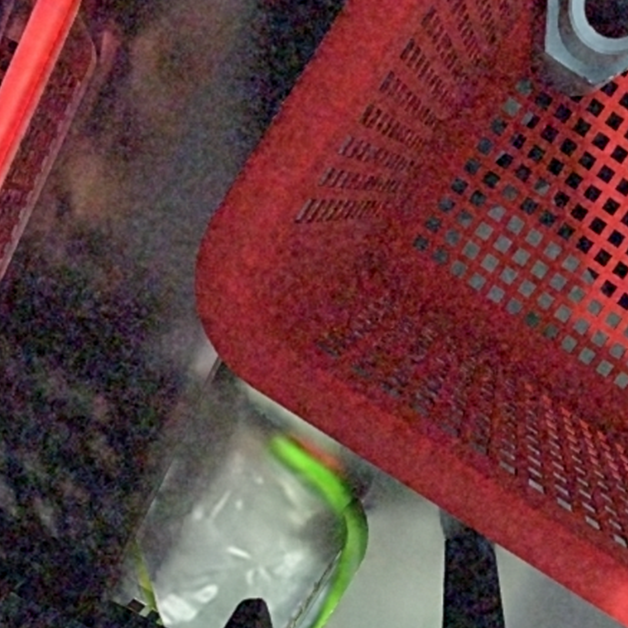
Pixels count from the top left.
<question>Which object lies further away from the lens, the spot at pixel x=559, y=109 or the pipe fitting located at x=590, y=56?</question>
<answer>spot at pixel x=559, y=109</answer>
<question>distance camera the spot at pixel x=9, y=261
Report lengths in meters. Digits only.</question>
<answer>0.431</answer>
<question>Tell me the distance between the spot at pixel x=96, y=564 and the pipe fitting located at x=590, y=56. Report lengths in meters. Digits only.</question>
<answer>0.341</answer>
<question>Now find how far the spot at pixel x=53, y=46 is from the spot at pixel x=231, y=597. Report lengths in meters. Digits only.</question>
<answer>0.594</answer>
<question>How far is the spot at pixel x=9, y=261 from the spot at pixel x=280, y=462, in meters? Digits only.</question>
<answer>0.362</answer>
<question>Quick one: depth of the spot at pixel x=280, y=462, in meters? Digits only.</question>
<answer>0.739</answer>
